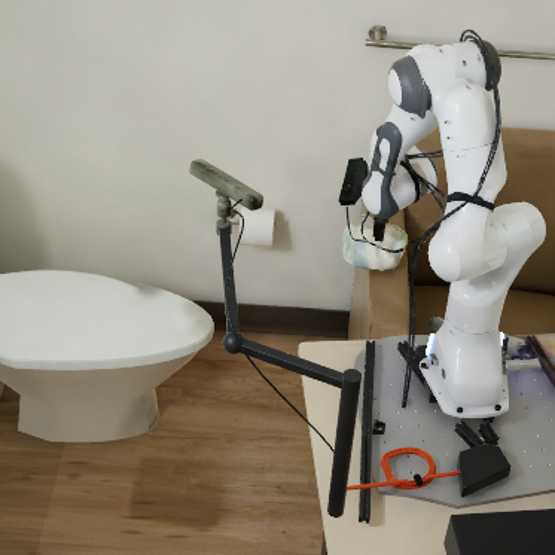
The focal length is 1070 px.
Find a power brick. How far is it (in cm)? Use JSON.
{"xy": [481, 469], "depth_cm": 207.5}
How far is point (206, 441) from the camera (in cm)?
324.5
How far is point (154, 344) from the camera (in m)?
2.94
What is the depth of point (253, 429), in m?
3.29
